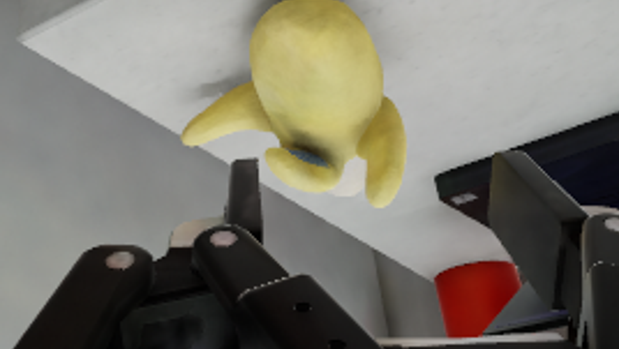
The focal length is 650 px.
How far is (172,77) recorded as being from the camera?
1.008 feet

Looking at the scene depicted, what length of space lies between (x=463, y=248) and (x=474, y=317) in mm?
75

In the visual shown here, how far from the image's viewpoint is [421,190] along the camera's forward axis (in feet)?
1.595

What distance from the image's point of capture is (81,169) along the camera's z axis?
0.390m

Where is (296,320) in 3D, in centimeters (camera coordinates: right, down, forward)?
(-0.2, 2.0, 9.3)

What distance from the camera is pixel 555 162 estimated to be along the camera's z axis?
16.48 inches

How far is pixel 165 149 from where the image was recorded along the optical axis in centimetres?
47.6

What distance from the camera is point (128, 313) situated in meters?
0.108

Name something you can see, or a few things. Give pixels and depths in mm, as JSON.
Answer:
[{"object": "banana plush toy", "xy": [322, 91], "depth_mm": 242}]

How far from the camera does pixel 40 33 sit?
263mm

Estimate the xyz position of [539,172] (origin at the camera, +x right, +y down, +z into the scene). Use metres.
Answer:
(0.052, -0.001, 0.154)

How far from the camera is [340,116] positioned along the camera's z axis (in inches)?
10.07
